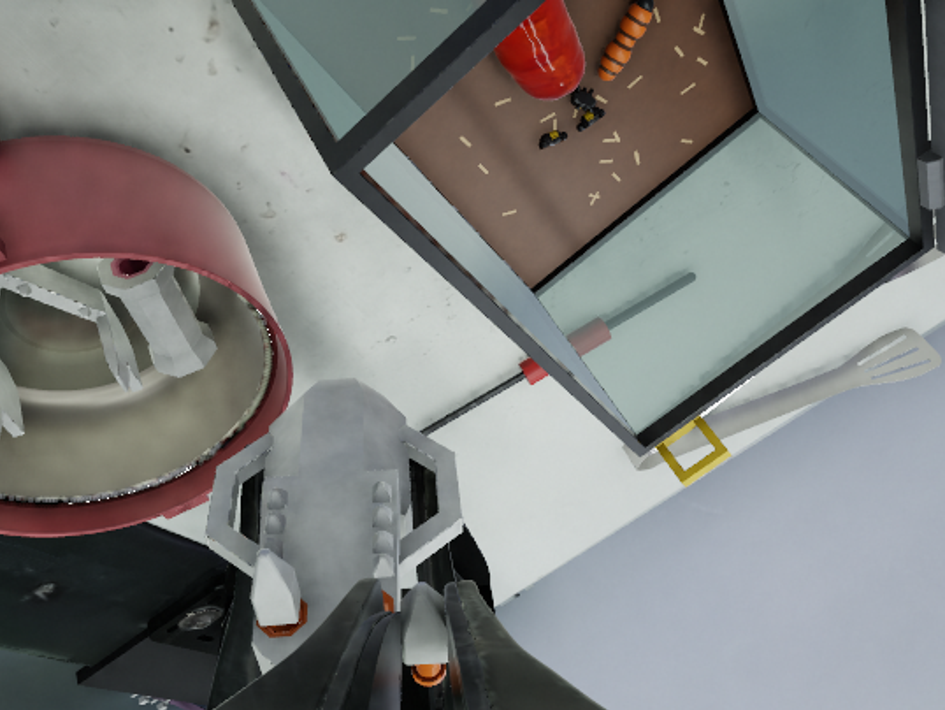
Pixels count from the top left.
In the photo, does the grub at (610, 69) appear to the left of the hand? no
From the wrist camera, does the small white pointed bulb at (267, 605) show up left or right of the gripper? left
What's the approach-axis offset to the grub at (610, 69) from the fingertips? 24.2 cm
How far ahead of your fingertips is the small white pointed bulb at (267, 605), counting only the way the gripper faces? 1.5 cm
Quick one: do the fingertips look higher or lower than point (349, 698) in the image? higher
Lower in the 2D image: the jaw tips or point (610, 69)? the jaw tips
